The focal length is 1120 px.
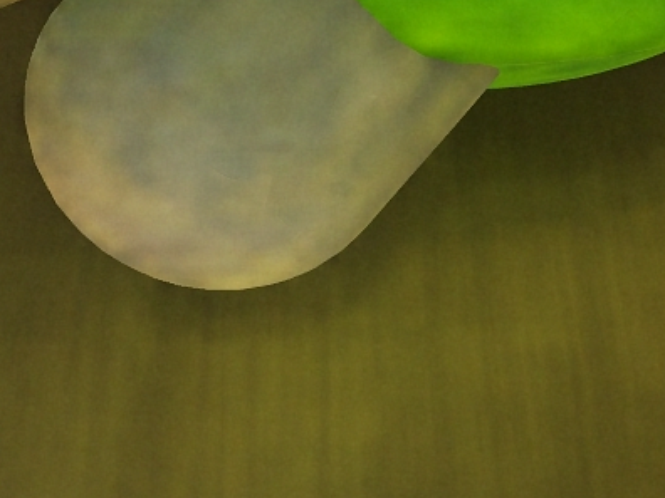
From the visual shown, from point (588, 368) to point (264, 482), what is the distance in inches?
1.99

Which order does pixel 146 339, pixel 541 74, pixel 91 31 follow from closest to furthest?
pixel 91 31
pixel 541 74
pixel 146 339

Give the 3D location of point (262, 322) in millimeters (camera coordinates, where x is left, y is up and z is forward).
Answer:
(11, -11, 170)

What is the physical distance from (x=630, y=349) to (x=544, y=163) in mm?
34

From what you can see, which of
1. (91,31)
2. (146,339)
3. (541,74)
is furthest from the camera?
(146,339)

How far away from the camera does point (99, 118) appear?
0.365 ft

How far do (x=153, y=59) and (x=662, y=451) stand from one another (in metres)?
0.095

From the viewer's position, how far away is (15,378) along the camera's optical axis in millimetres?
165

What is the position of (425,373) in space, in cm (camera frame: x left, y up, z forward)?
(-1.4, -1.8, 16.6)

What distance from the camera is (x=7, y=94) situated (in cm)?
18.9

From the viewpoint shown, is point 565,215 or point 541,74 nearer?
point 541,74

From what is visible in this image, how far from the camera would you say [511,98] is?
0.622ft

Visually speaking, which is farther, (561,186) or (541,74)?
(561,186)

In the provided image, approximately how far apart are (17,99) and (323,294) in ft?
0.208

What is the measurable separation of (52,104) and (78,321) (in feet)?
0.200

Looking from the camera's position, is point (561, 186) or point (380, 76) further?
point (561, 186)

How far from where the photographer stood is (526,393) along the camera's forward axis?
0.165 meters

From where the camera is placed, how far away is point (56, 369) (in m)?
0.166

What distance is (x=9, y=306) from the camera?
0.171 metres

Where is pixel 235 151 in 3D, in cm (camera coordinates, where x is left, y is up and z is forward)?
(1.0, 1.0, 11.0)

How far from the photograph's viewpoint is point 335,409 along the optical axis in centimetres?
16.4

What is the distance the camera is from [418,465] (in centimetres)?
16.0

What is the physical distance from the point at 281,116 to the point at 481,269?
7.2 cm
